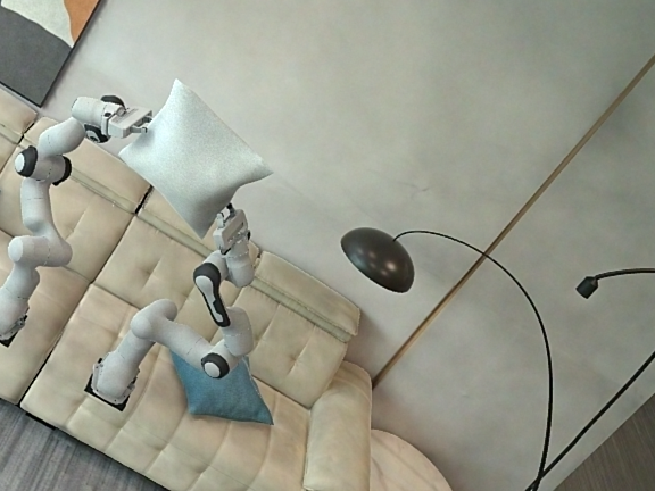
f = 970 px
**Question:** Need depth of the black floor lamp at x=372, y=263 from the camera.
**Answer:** About 4.20 m

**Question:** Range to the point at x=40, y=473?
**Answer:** About 3.84 m

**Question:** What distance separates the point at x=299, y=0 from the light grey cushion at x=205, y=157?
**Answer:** About 1.30 m

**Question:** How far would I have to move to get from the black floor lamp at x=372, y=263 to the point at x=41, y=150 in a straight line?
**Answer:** About 1.47 m

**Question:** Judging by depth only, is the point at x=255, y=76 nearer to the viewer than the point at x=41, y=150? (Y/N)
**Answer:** N

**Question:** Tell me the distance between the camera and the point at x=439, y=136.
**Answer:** About 4.45 m

